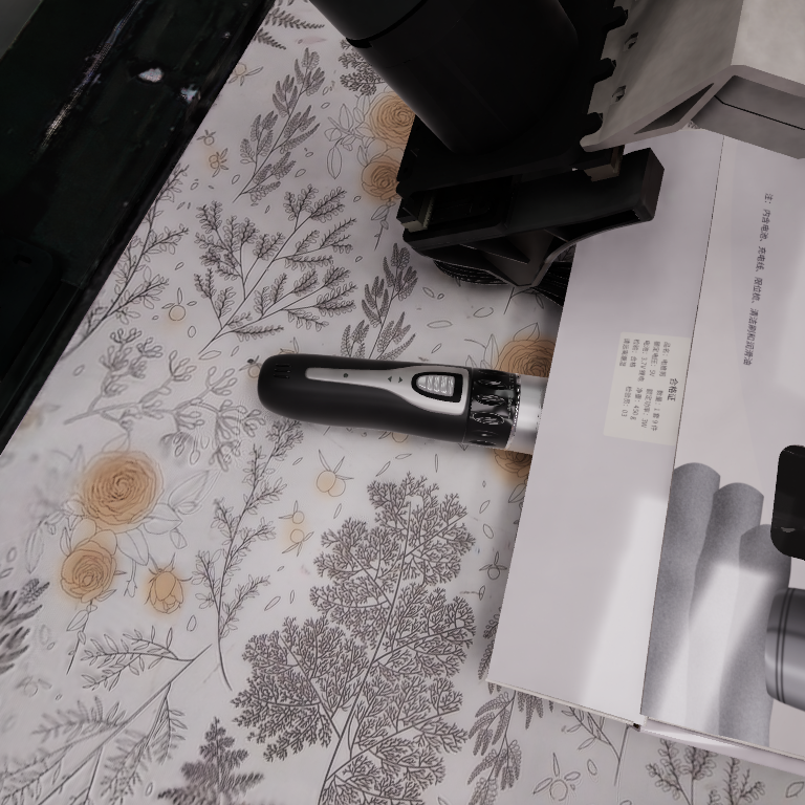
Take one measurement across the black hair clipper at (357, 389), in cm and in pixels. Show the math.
Real size ≈ 13.2 cm
Endpoints: (258, 376), (540, 415)
Size in the image = √((540 − 258)² + (415 − 376)²) = 285 px
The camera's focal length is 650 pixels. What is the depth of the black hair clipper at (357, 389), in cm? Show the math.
Distance from the camera = focal length × real size / size in the image = 650 × 13.2 / 285 = 30.1 cm
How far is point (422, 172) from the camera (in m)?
0.248
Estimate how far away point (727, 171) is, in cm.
30.3
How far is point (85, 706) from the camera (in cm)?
30.1
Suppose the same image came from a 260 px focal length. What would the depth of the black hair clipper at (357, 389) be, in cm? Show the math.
Distance from the camera = focal length × real size / size in the image = 260 × 13.2 / 285 = 12.0 cm
